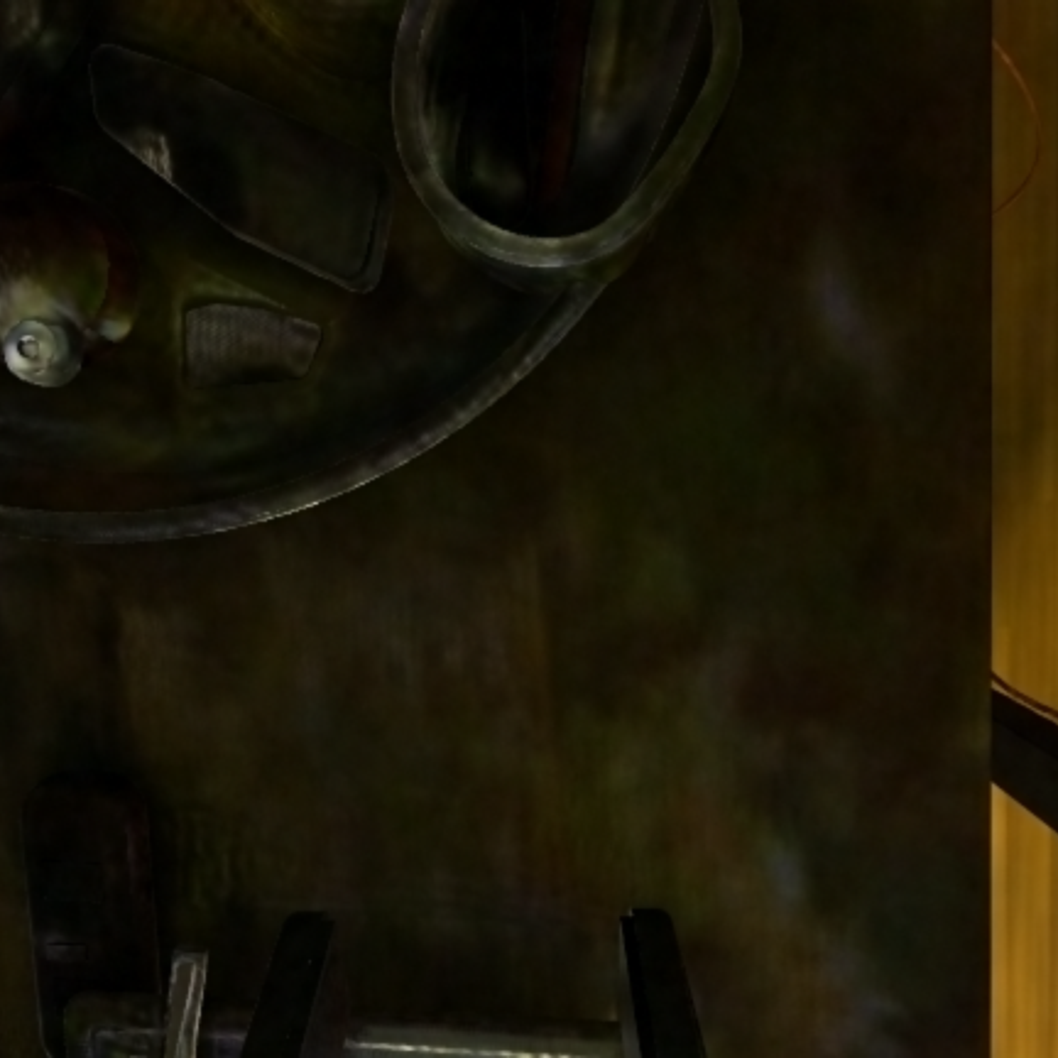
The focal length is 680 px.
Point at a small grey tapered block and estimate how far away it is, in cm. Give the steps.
Position in the image: (273, 339)
Edges: (186, 346), (320, 346)
Apparent size = 320 - 186 = 134 px
Physical size ~ 3.6 cm
Depth = focal length * physical size / apparent size = 680 * 3.6 / 134 = 18.3 cm
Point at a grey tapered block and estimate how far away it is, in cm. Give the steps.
Position in the image: (226, 153)
Edges: (93, 96), (389, 234)
Apparent size = sqrt((389 - 93)**2 + (234 - 96)**2) = 327 px
Physical size ~ 8.0 cm
Depth = focal length * physical size / apparent size = 680 * 8.0 / 327 = 16.6 cm
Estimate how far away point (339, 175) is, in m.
0.162
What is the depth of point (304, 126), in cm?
16.3
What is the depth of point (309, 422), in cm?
17.0
